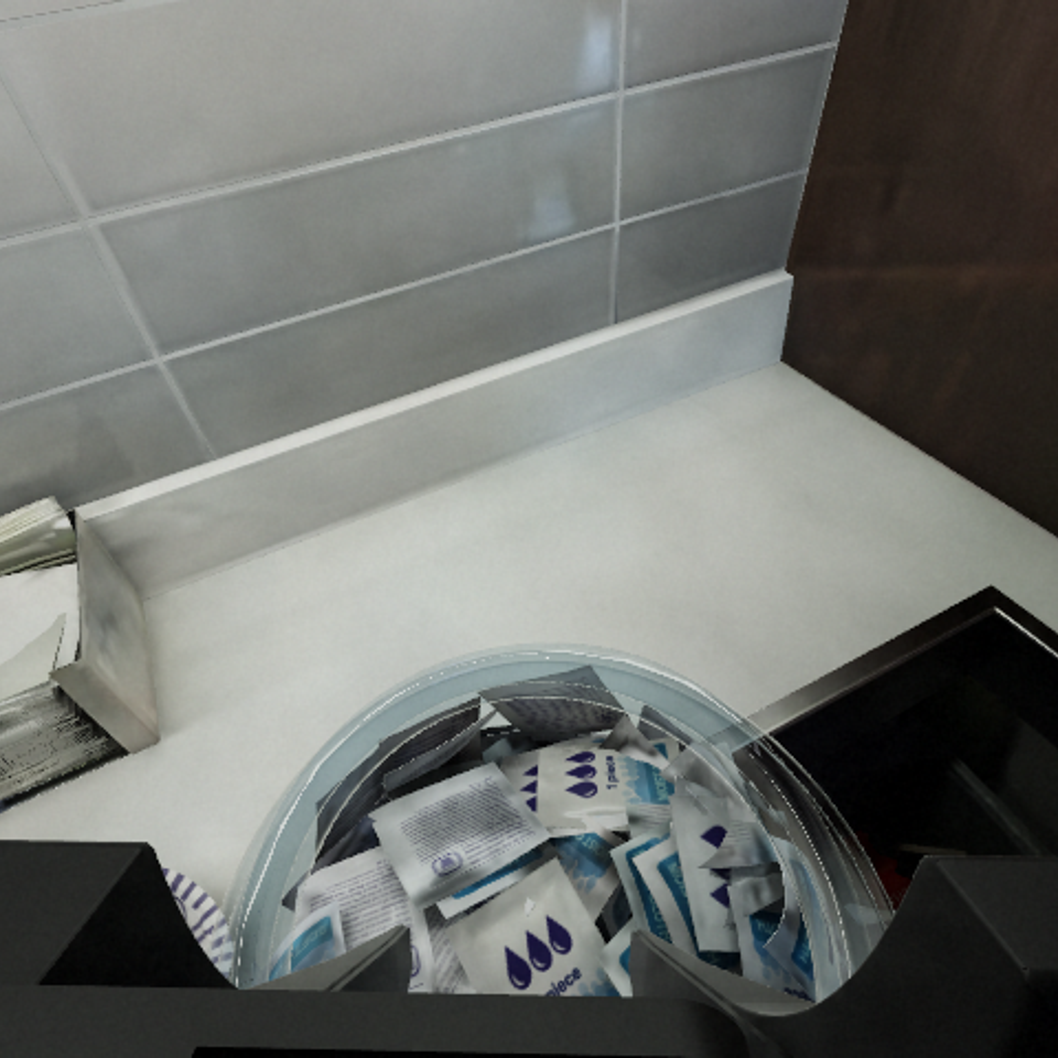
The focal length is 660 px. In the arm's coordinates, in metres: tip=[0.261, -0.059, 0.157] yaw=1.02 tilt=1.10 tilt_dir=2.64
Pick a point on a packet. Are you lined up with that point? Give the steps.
Packet: at (589, 776)
Where the gripper would land if lowered vertically: (540, 1009)
Offset right in the image ~ 0.020 m
Offset up in the image ~ 0.079 m
Image right, in the arm's axes = (cos(yaw), sin(yaw)) = (cos(1.02), sin(1.02)) = (0.523, 0.852)
Image up, in the arm's axes = (-sin(yaw), cos(yaw)) = (-0.852, 0.523)
Move = offset right * image right + offset up * image up = 0.020 * (0.523, 0.852) + 0.079 * (-0.852, 0.523) = (-0.057, 0.058) m
Target = tip + move = (0.261, -0.059) + (-0.057, 0.058) = (0.204, -0.001) m
Length of the move = sqrt((-0.057)**2 + 0.058**2) = 0.081 m
Lined up (within 0.02 m)? 0.081 >= 0.02, so no
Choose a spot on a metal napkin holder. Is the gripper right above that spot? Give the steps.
Metal napkin holder: at (131, 710)
Where the gripper would land if lowered vertically: (540, 1009)
Offset right in the image ~ -0.295 m
Offset up in the image ~ 0.193 m
Image right, in the arm's axes = (cos(yaw), sin(yaw)) = (cos(1.02), sin(1.02)) = (0.523, 0.852)
Image up, in the arm's axes = (-sin(yaw), cos(yaw)) = (-0.852, 0.523)
Move = offset right * image right + offset up * image up = -0.295 * (0.523, 0.852) + 0.193 * (-0.852, 0.523) = (-0.319, -0.150) m
Target = tip + move = (0.261, -0.059) + (-0.319, -0.150) = (-0.058, -0.209) m
Length of the move = sqrt((-0.319)**2 + (-0.150)**2) = 0.353 m
Lined up (within 0.02 m)? 0.353 >= 0.02, so no
